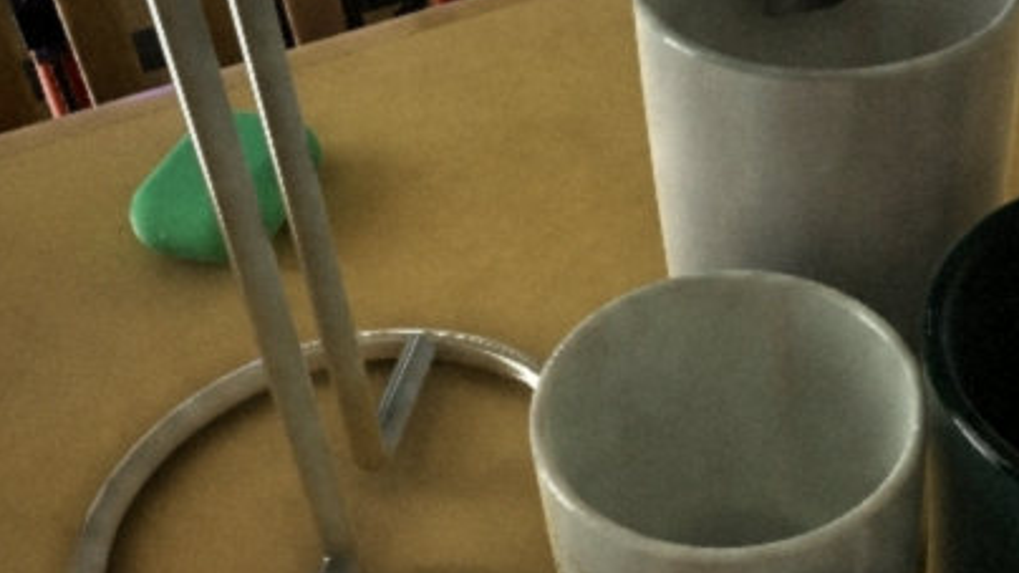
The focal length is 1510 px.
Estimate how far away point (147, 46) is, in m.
1.857
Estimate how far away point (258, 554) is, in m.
0.372
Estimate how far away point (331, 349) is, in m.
0.351
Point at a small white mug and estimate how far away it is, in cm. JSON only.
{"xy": [790, 417], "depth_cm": 33.9}
